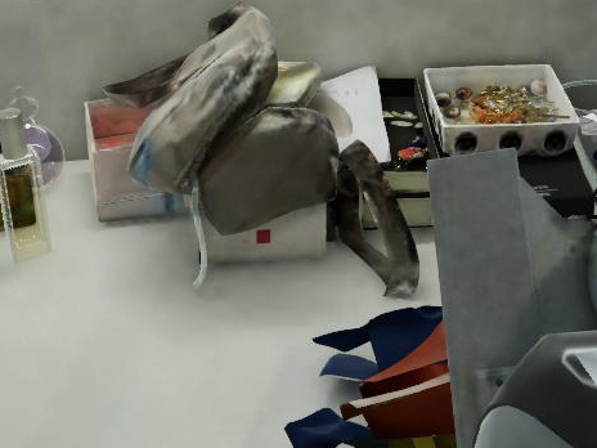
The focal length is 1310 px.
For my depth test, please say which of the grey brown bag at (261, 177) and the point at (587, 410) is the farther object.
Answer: the grey brown bag at (261, 177)
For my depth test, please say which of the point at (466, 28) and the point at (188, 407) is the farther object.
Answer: the point at (466, 28)
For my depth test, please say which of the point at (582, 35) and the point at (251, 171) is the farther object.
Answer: the point at (582, 35)
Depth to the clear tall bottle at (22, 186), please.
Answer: approximately 95.8 cm
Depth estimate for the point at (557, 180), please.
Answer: approximately 100.3 cm
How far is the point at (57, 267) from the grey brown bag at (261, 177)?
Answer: approximately 18.5 cm
